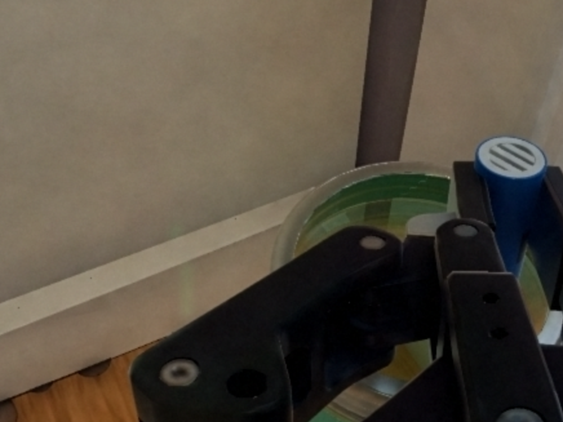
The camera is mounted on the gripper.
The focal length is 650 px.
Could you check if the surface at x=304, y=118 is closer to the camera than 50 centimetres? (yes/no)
yes
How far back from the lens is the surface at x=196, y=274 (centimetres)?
around 33.0 centimetres
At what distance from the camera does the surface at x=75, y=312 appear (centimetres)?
around 30.6 centimetres
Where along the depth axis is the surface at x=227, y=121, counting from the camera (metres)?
around 0.291 metres
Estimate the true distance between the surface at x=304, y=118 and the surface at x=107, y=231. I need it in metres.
around 0.108 metres
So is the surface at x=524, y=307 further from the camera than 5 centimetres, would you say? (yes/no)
yes
